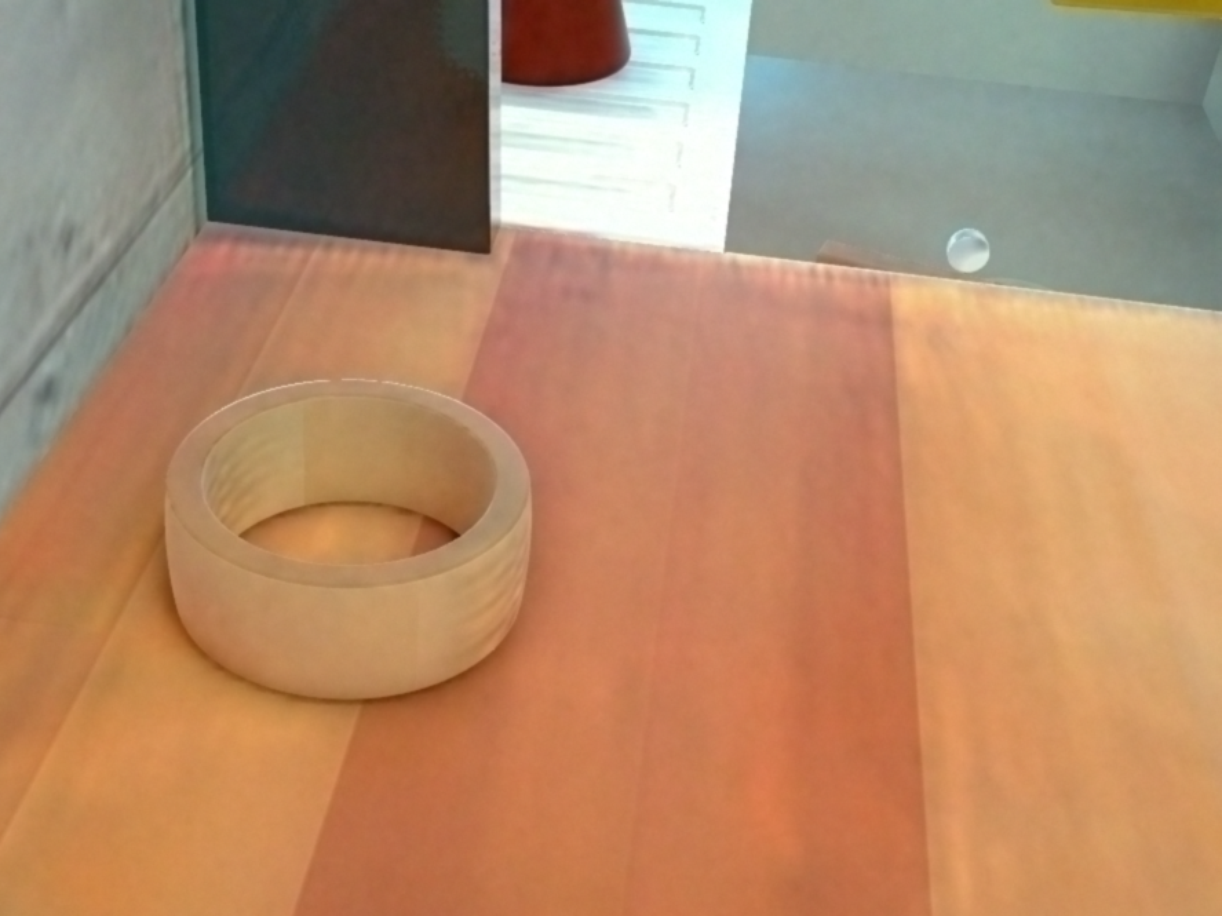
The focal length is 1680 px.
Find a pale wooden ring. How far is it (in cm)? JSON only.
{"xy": [305, 449], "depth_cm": 20.3}
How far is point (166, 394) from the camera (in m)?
0.23
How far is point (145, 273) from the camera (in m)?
0.24
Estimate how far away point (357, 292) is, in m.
0.25
